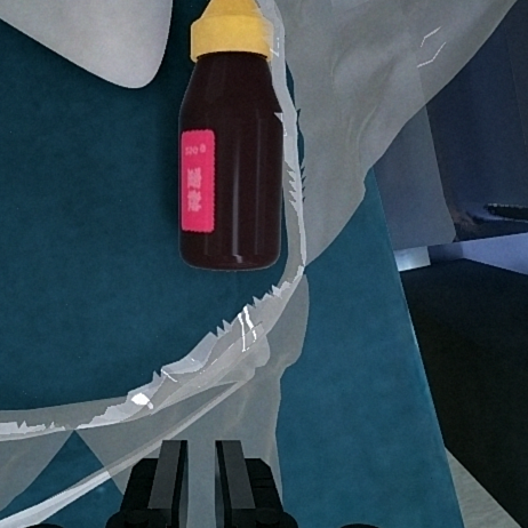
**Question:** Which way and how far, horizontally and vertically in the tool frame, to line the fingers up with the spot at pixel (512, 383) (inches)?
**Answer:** Move 8.8 in right and 2.5 in down.

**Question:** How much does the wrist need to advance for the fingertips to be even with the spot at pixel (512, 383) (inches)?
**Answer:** Approx. 10.3 in.

